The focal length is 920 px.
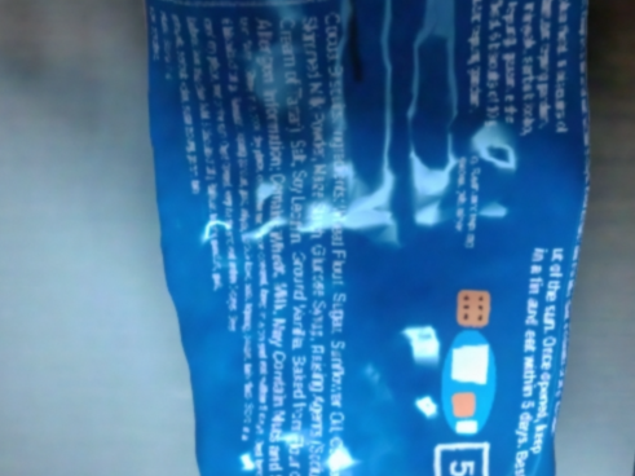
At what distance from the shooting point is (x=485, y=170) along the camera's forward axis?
121mm

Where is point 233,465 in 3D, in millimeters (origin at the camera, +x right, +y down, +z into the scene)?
(-12, 33, 137)

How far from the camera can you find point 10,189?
14.9 centimetres

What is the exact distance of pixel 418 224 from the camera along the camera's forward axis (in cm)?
12.6

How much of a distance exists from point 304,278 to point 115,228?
1.43 inches

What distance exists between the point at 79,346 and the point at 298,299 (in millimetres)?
47

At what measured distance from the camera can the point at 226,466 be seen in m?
0.137

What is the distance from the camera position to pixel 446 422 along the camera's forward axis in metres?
0.131

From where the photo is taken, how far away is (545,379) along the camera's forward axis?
0.131m

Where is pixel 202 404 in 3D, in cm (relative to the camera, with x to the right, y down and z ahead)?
(-1.7, 2.5, 13.8)

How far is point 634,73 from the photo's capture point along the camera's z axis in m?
0.134

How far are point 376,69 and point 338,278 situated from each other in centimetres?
3.1

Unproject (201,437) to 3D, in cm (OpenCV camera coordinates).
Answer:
(-1.7, 3.0, 14.0)

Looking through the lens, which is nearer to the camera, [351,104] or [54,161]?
[351,104]

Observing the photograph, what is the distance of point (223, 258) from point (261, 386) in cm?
1.9

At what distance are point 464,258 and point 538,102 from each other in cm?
2.4

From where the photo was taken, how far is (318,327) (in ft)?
0.432

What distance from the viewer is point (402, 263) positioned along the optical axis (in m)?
0.128

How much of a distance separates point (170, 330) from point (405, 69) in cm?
6.6
